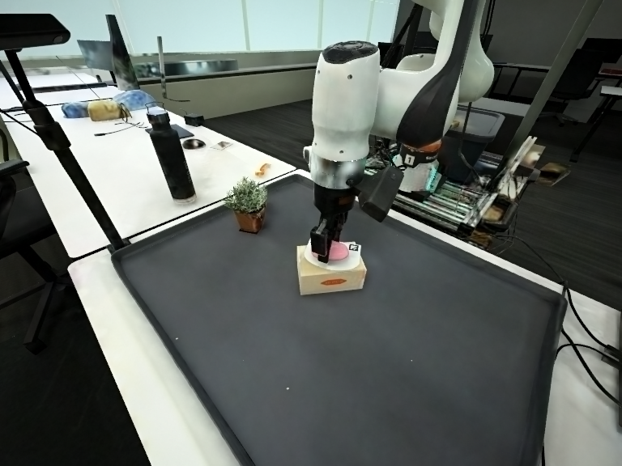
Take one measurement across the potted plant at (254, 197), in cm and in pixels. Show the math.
Physical size ≈ 12.1 cm
Endpoints: (236, 219), (266, 185)
Size in pixels = √((266 − 236)² + (219 − 185)²) = 45 px
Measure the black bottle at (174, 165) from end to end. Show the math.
Physical size ≈ 23.5 cm
Endpoints: (160, 124), (188, 203)
Size in pixels = √((188 − 160)² + (203 − 124)²) = 84 px
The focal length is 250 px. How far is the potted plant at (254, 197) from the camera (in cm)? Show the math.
Distance from the camera = focal length × physical size ÷ size in pixels = 250 × 12.1 ÷ 45 = 67.2 cm
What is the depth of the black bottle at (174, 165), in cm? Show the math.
Distance from the camera = focal length × physical size ÷ size in pixels = 250 × 23.5 ÷ 84 = 69.9 cm
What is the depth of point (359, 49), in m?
0.29
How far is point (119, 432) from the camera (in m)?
0.94
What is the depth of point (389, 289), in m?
0.55
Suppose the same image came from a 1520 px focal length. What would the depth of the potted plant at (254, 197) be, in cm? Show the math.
Distance from the camera = focal length × physical size ÷ size in pixels = 1520 × 12.1 ÷ 45 = 408.7 cm
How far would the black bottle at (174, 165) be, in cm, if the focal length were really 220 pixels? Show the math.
Distance from the camera = focal length × physical size ÷ size in pixels = 220 × 23.5 ÷ 84 = 61.5 cm
